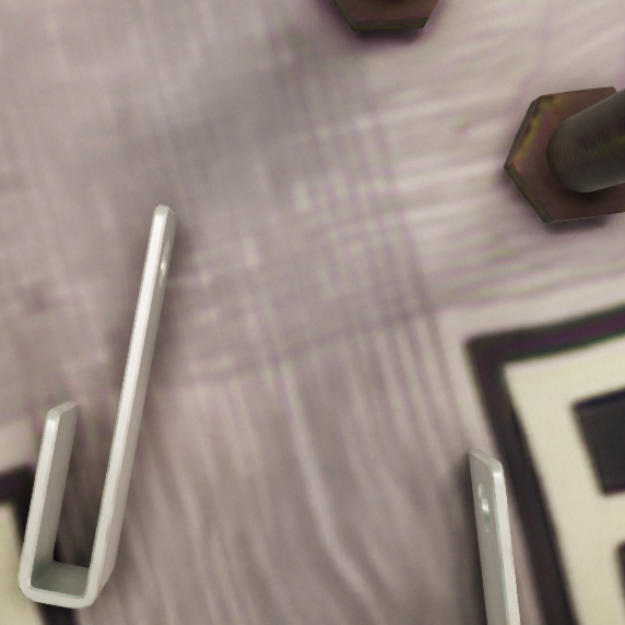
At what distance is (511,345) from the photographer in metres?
0.134

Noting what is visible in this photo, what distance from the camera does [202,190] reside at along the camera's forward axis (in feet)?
0.433

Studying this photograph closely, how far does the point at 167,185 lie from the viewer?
0.132 meters

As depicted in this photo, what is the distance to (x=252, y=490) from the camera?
0.435 ft

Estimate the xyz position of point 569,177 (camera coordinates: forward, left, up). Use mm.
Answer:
(123, -28, 15)

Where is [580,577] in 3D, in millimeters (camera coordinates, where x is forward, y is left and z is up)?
(134, -33, -32)

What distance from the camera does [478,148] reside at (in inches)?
5.25

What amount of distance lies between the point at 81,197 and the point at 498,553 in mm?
63

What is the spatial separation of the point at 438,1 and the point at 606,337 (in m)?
0.045

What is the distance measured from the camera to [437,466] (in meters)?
0.134

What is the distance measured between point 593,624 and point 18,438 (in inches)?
2.89

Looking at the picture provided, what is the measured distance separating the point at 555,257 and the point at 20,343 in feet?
0.213

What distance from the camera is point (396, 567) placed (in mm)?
133

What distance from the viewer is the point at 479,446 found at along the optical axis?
13.4 centimetres

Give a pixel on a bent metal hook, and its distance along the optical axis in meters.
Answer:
(79,582), 0.124 meters
